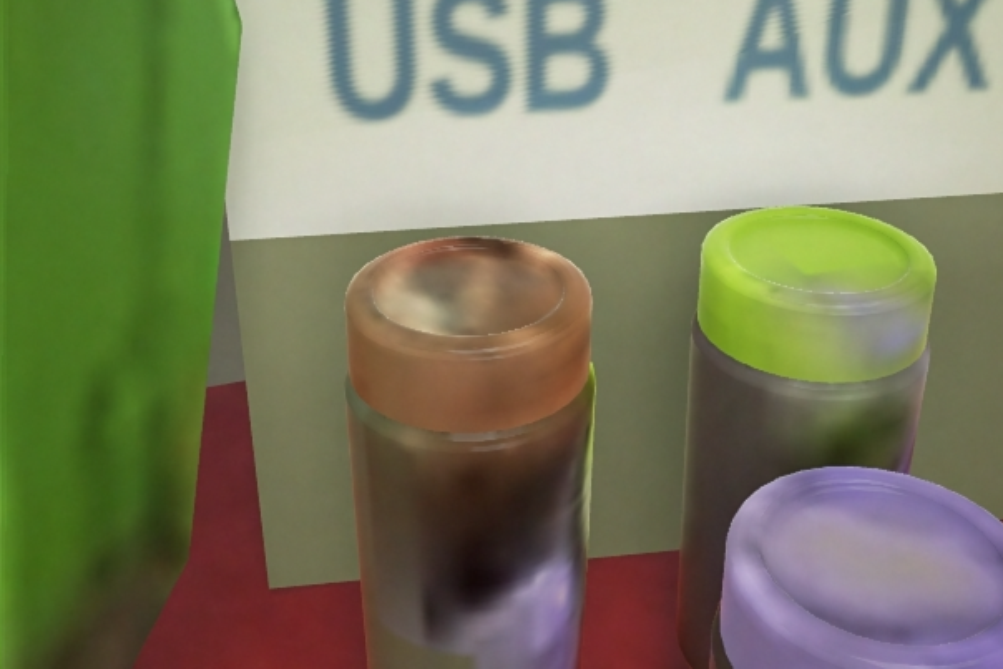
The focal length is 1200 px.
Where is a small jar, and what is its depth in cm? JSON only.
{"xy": [447, 390], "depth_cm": 17.9}
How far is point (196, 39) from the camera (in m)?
0.198
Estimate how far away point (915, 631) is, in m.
0.146
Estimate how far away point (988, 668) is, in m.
0.140
